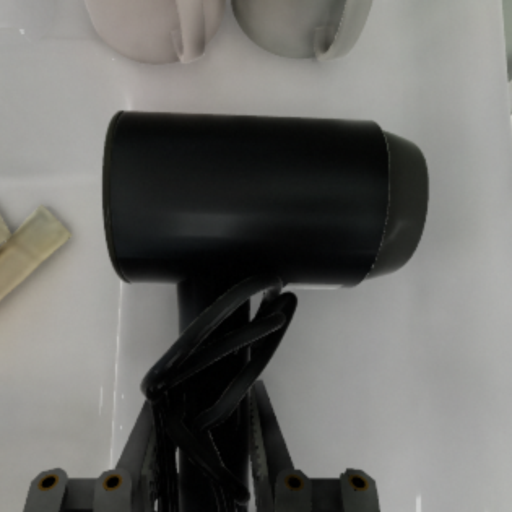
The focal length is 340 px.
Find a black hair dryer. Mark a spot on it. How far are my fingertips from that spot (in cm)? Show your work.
Where the fingertips would meet: pixel (208, 403), depth ≈ 16.8 cm
Black hair dryer: pixel (272, 177), depth ≈ 11.6 cm
Forward = object depth − fingertip depth = 11.6 − 16.8 = -5.2 cm
Right of the fingertips ≈ 2.3 cm
Down from the fingertips ≈ -9.3 cm
Distance = √(forward² + right² + down²) = √((-5.2)² + 2.3² + (-9.3)²) = 10.9 cm
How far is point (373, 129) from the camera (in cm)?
12.3
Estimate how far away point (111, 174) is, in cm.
11.6
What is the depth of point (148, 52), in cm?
20.0
